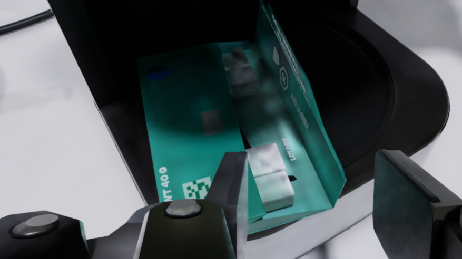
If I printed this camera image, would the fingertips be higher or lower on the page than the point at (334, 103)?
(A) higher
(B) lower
(B) lower
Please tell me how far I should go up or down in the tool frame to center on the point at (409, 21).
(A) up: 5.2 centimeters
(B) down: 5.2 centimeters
(A) up: 5.2 centimeters
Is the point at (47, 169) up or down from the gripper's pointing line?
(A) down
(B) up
(A) down
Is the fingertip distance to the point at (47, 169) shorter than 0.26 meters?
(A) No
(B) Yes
(B) Yes
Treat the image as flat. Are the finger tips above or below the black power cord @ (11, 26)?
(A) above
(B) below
(B) below
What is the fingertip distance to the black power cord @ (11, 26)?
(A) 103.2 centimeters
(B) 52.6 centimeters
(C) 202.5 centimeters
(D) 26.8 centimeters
(D) 26.8 centimeters
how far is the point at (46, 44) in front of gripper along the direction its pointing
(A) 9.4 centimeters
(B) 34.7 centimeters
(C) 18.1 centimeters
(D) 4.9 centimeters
(C) 18.1 centimeters
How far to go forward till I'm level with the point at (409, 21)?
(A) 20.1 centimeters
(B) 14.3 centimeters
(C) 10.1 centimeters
(A) 20.1 centimeters
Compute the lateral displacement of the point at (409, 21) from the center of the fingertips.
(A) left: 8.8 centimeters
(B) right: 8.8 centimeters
(B) right: 8.8 centimeters
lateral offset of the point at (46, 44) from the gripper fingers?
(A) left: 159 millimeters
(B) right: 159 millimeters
(A) left: 159 millimeters
